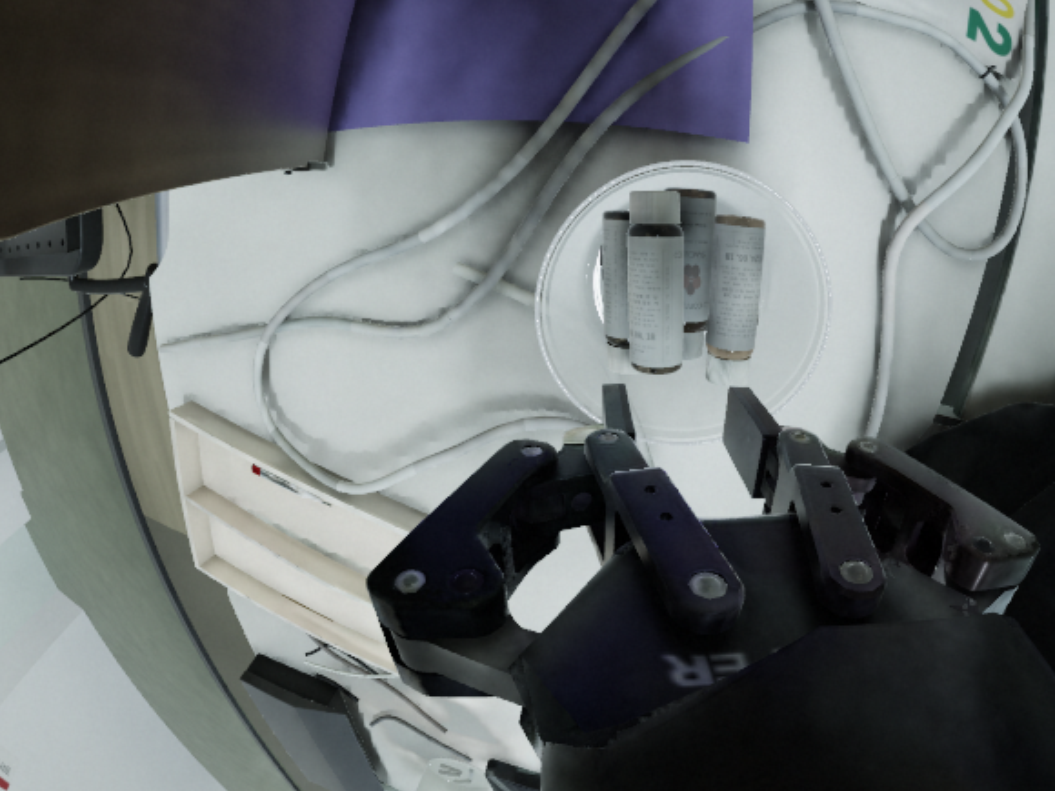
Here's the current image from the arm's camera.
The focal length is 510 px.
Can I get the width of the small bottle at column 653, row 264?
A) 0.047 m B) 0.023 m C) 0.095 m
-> B)
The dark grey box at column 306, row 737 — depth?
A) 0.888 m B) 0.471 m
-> B)
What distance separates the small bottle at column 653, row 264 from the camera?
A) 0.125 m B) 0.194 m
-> B)
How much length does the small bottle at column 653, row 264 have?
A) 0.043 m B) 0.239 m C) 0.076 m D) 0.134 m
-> C)
